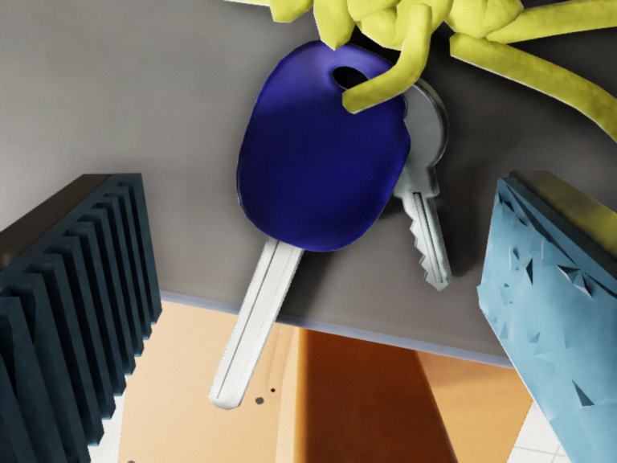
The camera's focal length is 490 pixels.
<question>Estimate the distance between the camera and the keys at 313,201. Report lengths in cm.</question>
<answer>8.5 cm</answer>
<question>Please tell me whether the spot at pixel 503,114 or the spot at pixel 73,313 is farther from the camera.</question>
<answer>The spot at pixel 503,114</answer>
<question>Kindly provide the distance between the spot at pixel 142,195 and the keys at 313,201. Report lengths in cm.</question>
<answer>2.8 cm</answer>
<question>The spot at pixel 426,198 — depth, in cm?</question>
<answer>8.6 cm</answer>
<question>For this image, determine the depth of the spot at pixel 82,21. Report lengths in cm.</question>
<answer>8.4 cm</answer>
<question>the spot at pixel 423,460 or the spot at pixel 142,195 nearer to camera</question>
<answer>The spot at pixel 142,195</answer>
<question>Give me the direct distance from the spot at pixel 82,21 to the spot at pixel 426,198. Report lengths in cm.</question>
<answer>6.6 cm</answer>
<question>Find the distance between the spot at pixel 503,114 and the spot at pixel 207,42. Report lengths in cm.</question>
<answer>5.3 cm</answer>
